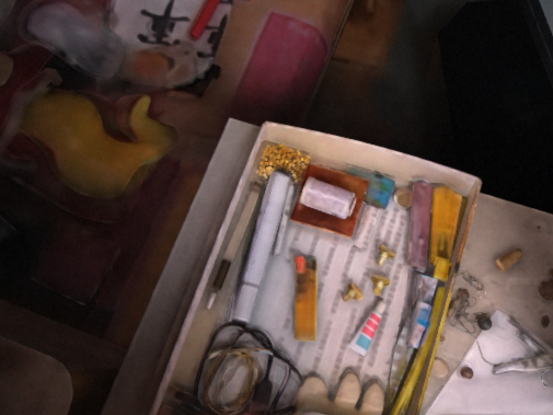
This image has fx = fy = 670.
From the translucent plastic bag at pixel <85, 44>, how far is the purple rectangular block at pixel <421, 242>? No need to be exact. ~26 in
distance from camera to the yellow toy at pixel <94, 140>? No need to be exact. It's roughly 37 in from the lens.
Please report the distance between the lens and the surface at <124, 0>. No need to be exact. It's roughly 43 in from the lens.
Looking at this photo, what's the depth of the dark maroon box at pixel <75, 278>? No need to be exact. Close to 37 in.
Determine whether the translucent plastic bag at pixel <85, 44> or the purple rectangular block at pixel <421, 242> is closer to the camera. The purple rectangular block, it seems.
